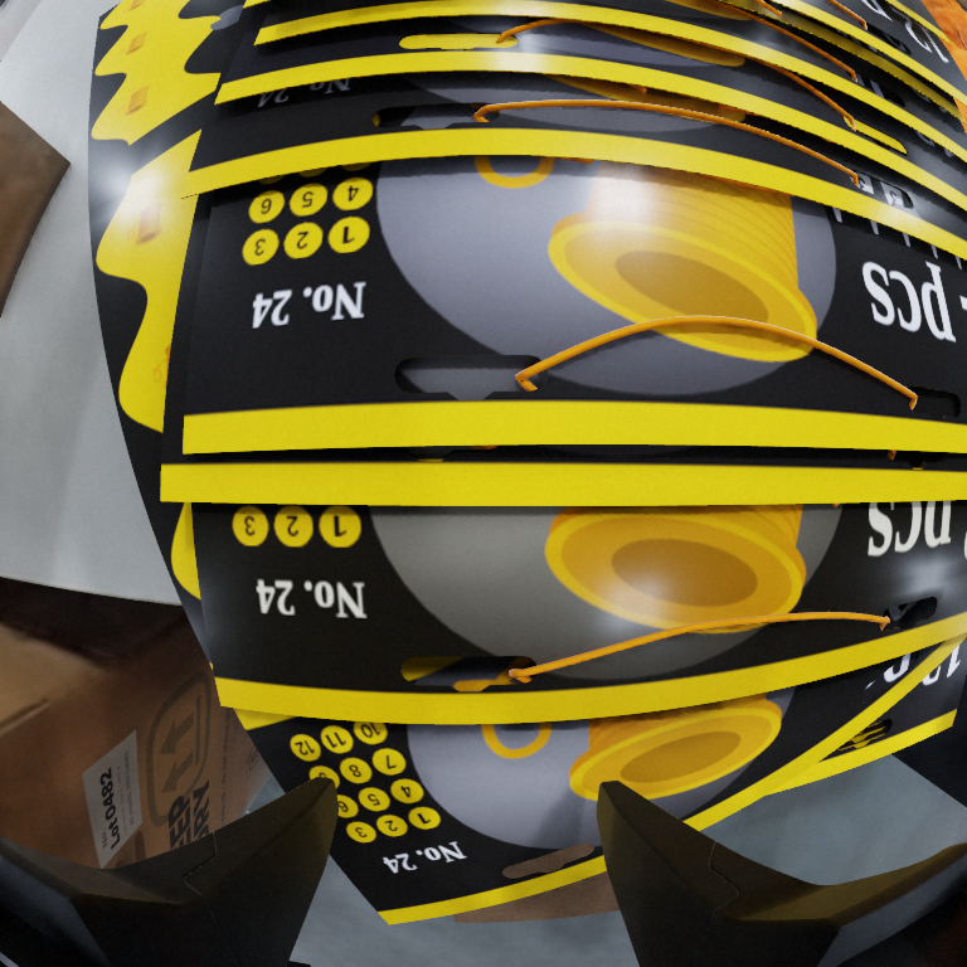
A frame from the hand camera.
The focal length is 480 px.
Tell me how far into the scene the surface at (174, 518) sits, measured from the camera. Answer in millimeters.
I'd say 102 mm.
The surface at (343, 796), left of the hand or right of it?
Left, as far as I can tell.
In gripper terms, how much left/right and up/down until the tool tip points at the surface at (174, 518) (millimeters)?
Move 72 mm left and 63 mm up to align with the surface at (174, 518).
How far would the fingers have to move in a straight line to touch the surface at (90, 800) (millimeters)?
Close to 353 mm.
if the hand moves 27 mm straight ahead, does it still fall short of the surface at (343, 796)
Yes or no?
no
